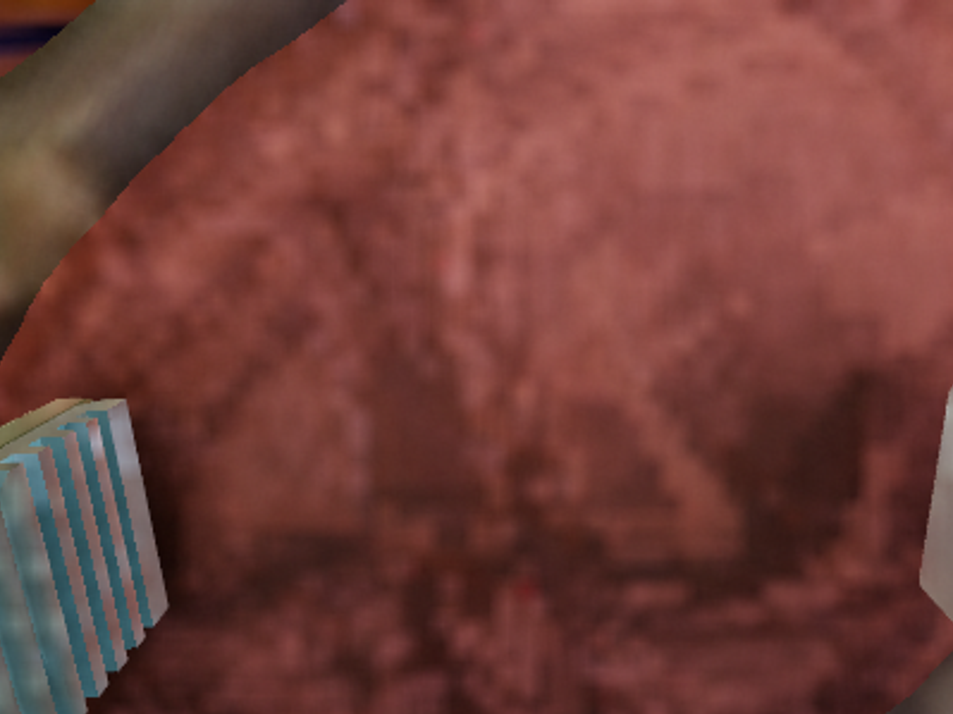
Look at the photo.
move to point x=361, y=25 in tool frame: Left by 1.9 cm, up by 4.7 cm, forward by 2.0 cm
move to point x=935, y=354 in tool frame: Right by 4.8 cm, up by 1.1 cm, forward by 1.8 cm
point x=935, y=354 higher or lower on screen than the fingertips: Higher
